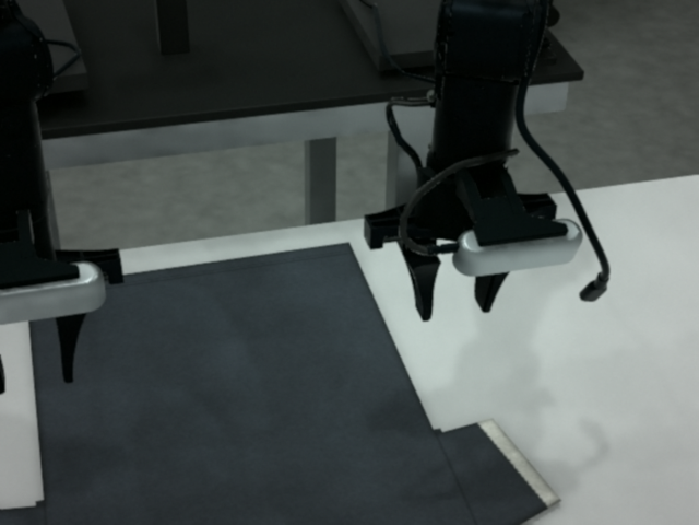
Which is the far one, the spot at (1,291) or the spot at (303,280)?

spot at (303,280)

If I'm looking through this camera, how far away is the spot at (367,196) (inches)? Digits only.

101.6

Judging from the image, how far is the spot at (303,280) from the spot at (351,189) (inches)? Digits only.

58.3

